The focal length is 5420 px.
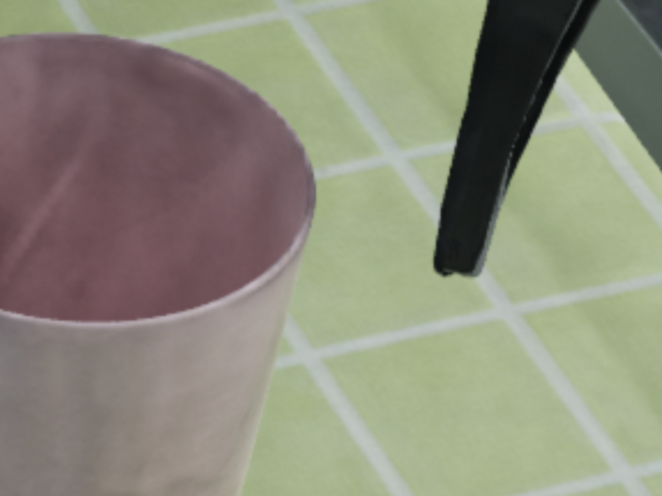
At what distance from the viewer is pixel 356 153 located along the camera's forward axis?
3.298 feet

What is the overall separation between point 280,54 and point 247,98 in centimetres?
14.9

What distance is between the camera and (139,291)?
0.908 metres

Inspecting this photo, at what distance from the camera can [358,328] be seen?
3.166 feet

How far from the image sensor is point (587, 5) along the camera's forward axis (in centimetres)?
86.3

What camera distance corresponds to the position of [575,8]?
834 mm

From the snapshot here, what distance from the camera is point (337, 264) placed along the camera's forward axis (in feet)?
3.212

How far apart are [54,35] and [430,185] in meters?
0.133

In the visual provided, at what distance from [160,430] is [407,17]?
0.210 metres

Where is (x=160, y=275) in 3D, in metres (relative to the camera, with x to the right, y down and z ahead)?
(-0.028, 0.005, 0.905)

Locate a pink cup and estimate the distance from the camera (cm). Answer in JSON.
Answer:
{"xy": [167, 250], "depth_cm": 90.2}

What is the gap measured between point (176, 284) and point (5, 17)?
0.138 m

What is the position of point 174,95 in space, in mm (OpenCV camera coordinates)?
(-26, -25, 887)

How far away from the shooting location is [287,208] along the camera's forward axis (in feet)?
2.861

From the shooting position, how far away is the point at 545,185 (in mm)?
1003
